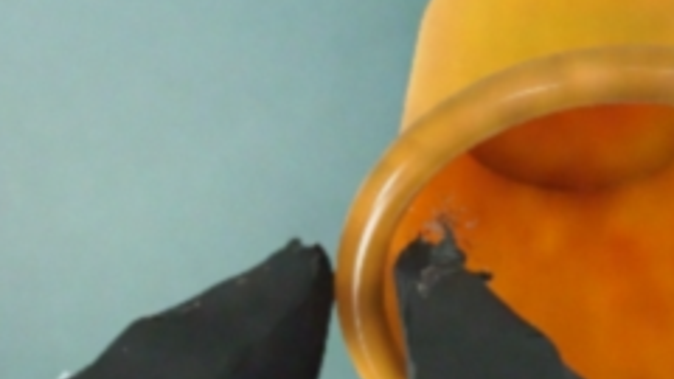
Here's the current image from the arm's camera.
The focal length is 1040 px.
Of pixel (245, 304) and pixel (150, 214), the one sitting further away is pixel (150, 214).
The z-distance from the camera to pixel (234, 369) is 8cm.
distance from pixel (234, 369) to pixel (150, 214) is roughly 16cm
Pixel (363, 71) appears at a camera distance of 21cm.
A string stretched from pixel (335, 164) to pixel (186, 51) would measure 4cm.
